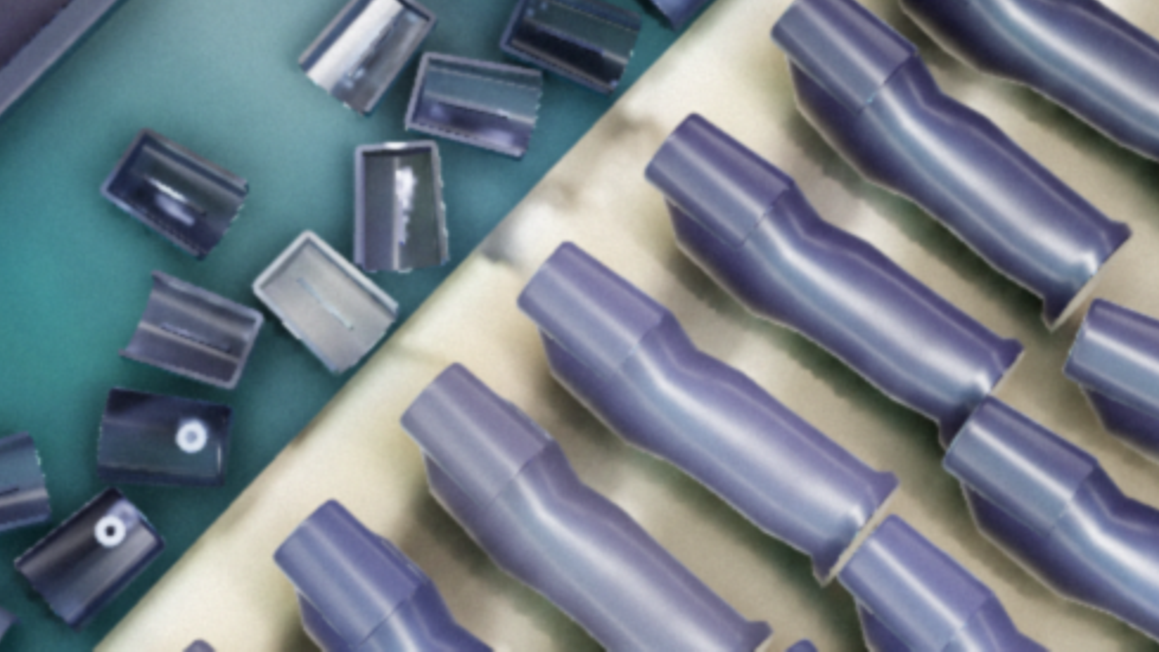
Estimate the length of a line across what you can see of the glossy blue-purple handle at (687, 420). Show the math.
Real size: about 2.5 cm
Opposite edges: (660, 459), (728, 365)
Size in pixels = sqrt((728 - 660)^2 + (459 - 365)^2) = 116 px
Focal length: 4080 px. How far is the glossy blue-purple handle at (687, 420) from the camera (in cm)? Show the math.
Distance from the camera = focal length * real size / size in pixels = 4080 * 2.5 / 116 = 87.9 cm
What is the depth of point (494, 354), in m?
0.927
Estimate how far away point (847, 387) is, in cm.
92.5
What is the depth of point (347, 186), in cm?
94.4
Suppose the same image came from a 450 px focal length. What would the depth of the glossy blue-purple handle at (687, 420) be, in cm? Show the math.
Distance from the camera = focal length * real size / size in pixels = 450 * 2.5 / 116 = 9.7 cm
